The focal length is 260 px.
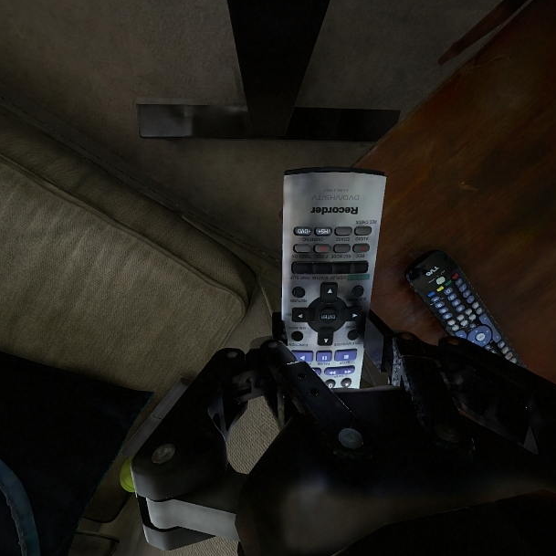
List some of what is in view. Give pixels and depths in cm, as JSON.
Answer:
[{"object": "silver remote", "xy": [317, 321], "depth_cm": 15.0}]

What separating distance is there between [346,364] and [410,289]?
0.593 feet

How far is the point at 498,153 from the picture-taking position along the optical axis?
26.4 cm

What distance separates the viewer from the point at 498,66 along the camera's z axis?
24.3 centimetres

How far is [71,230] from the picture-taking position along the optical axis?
0.389 meters

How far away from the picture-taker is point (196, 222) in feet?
1.738

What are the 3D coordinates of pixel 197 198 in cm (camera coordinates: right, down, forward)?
(-24.6, -24.4, 79.8)

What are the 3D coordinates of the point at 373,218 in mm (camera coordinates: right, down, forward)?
(48, -30, 133)

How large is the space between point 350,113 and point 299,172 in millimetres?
645

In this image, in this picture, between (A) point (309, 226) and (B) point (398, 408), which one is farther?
(A) point (309, 226)

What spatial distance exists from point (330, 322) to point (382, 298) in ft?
0.586

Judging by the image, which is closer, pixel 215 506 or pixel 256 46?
pixel 215 506

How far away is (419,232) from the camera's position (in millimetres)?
283

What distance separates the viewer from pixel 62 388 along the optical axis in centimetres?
40.5

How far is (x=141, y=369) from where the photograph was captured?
463mm

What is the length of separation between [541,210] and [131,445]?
696mm

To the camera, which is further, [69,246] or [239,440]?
[69,246]

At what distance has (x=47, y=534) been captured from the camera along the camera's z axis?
13.36 inches
